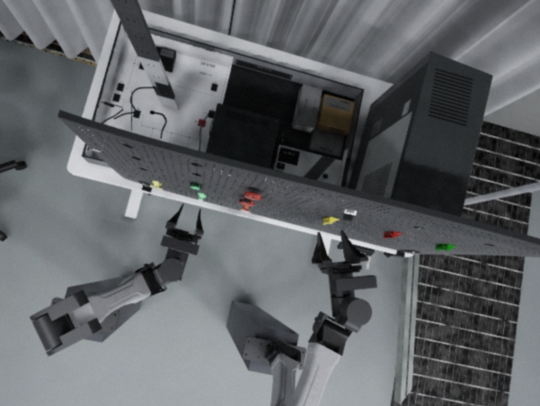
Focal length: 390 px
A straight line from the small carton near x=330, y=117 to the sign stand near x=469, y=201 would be sixty-one centimetres long.
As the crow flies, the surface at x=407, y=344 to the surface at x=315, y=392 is one hundred forty-nine centimetres.
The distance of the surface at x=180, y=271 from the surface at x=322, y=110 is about seventy-four centimetres.
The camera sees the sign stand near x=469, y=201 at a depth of one hundred forty-five centimetres.
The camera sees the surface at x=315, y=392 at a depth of eighty-three centimetres.
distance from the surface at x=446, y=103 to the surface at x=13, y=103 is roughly two hundred four centimetres
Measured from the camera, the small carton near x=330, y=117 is one hundred thirty-two centimetres away.
